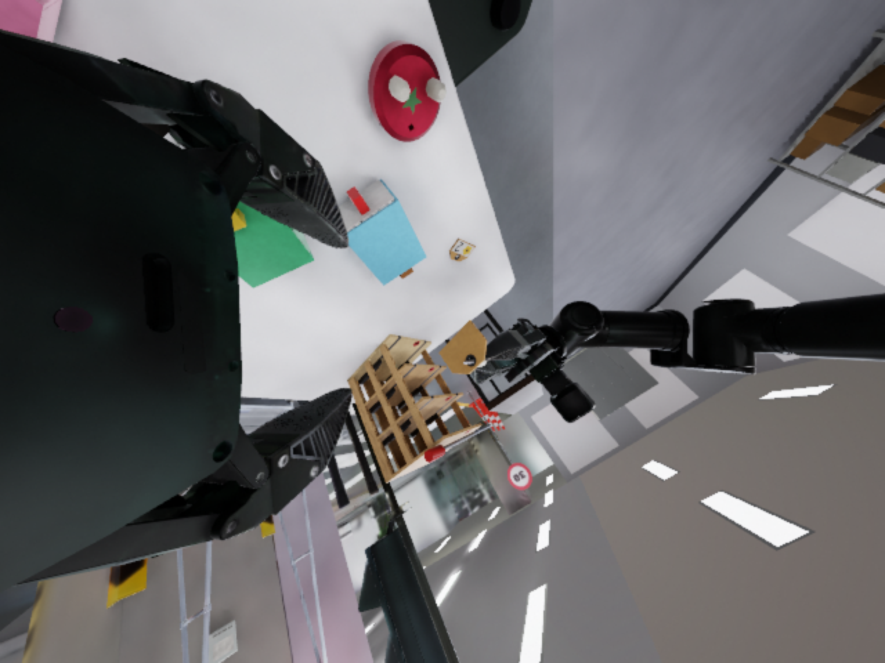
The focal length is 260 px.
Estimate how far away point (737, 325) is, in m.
0.429
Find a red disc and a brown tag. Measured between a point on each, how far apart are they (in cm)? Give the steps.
Red disc: pixel (426, 109), depth ≈ 26.6 cm
Brown tag: pixel (454, 354), depth ≈ 27.8 cm
Gap across the image ≈ 25.8 cm
Depth gap = 27.8 - 26.6 = 1.2 cm
Straight-line distance = √(gap across the image² + depth gap²) = √(25.8² + 1.2²) = 25.8 cm
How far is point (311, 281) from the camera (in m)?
0.384
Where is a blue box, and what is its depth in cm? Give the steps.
Position in the image: (393, 247)
Edges: (356, 187), (401, 278)
Span in pixels = √((401 - 356)² + (278 - 187)²) = 102 px
Physical span ≈ 14.0 cm
Distance from the camera = focal length × physical span / span in pixels = 260 × 14.0 / 102 = 35.7 cm
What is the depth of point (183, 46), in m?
0.184
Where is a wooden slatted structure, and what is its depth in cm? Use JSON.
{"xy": [385, 398], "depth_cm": 56.9}
